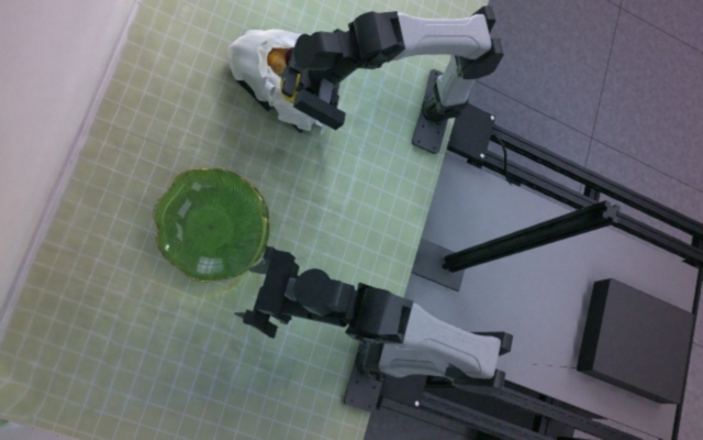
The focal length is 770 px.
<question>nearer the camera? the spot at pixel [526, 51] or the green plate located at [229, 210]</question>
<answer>The green plate located at [229, 210]</answer>
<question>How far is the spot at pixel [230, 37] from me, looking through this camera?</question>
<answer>About 1.66 metres</answer>
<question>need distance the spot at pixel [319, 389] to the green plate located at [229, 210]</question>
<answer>About 0.41 metres</answer>
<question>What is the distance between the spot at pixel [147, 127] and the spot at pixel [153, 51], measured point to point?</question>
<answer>About 0.17 metres</answer>
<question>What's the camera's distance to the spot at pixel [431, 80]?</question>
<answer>About 1.80 metres</answer>
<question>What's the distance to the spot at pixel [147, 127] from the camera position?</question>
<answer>About 1.56 metres</answer>
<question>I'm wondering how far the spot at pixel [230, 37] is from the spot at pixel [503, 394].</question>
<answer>About 1.00 metres</answer>
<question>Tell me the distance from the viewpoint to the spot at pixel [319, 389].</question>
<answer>About 1.57 metres</answer>
